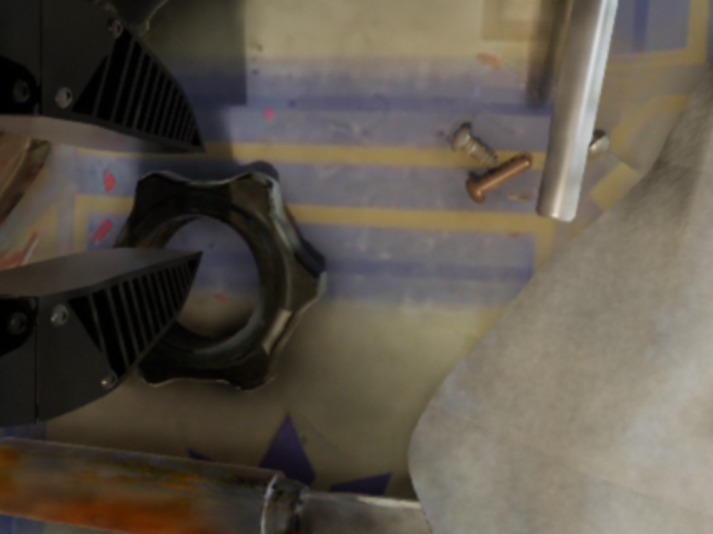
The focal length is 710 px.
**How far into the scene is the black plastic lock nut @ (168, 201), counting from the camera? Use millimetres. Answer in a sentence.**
Looking through the camera, the black plastic lock nut @ (168, 201) is about 215 mm away.

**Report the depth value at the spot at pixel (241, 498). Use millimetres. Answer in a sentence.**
Relative to the camera, the spot at pixel (241, 498) sits at a depth of 210 mm.

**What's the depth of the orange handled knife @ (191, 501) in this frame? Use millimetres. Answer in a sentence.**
The orange handled knife @ (191, 501) has a depth from the camera of 213 mm.

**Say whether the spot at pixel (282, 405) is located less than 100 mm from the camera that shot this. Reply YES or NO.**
NO

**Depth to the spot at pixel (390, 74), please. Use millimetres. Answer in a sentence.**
Along the camera's viewing axis, the spot at pixel (390, 74) is 205 mm out.

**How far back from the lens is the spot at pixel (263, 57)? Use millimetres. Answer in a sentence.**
Along the camera's viewing axis, the spot at pixel (263, 57) is 215 mm out.

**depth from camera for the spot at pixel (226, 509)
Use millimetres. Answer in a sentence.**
Seen from the camera, the spot at pixel (226, 509) lies at a depth of 210 mm.

